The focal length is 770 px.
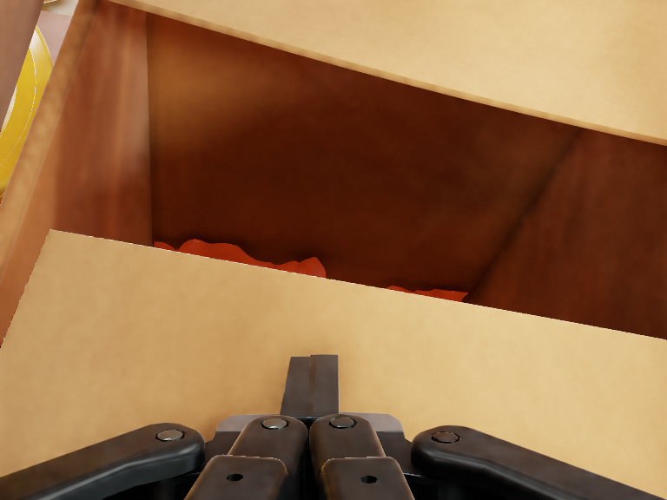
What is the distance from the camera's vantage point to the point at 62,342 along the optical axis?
0.191 metres

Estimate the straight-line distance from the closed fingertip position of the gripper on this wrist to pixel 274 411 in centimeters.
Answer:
1.3

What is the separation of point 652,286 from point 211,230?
0.328 metres

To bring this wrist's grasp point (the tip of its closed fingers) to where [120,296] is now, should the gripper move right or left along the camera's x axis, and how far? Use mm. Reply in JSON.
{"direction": "left", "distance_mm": 50}

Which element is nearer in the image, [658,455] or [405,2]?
[658,455]

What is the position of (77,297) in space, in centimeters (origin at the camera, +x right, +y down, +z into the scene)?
(-6.5, 1.2, 19.6)

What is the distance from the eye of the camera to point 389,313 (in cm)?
20.8

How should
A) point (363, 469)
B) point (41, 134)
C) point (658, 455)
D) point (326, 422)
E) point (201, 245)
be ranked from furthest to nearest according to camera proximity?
point (201, 245), point (41, 134), point (658, 455), point (326, 422), point (363, 469)

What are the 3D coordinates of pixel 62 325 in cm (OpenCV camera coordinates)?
(-6.7, 1.9, 19.2)

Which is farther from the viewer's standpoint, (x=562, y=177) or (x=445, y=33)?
(x=562, y=177)

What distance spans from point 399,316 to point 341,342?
1.8 cm

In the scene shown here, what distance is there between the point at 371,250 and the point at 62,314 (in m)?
0.376

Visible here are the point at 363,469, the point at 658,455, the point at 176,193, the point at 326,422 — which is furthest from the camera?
the point at 176,193

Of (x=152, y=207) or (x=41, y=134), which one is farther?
(x=152, y=207)

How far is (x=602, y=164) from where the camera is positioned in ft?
1.269

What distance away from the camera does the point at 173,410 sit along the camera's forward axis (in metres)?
0.189

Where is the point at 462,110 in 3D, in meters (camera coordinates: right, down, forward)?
(0.071, -0.076, 0.424)

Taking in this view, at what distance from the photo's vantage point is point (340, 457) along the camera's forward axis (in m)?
0.126

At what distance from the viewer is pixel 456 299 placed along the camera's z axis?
0.584 metres

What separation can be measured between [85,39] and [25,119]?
0.048 m

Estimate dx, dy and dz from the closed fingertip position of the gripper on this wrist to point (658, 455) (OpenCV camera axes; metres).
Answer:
(0.091, 0.018, 0.019)

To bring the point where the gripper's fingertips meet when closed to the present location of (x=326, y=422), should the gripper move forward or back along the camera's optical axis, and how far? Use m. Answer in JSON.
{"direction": "back", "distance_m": 0.047}

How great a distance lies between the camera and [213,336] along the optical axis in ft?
0.648

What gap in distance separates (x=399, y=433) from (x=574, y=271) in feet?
0.911

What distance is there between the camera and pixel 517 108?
10.11 inches

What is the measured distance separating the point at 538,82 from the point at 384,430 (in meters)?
0.166

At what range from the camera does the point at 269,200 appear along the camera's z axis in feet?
1.695
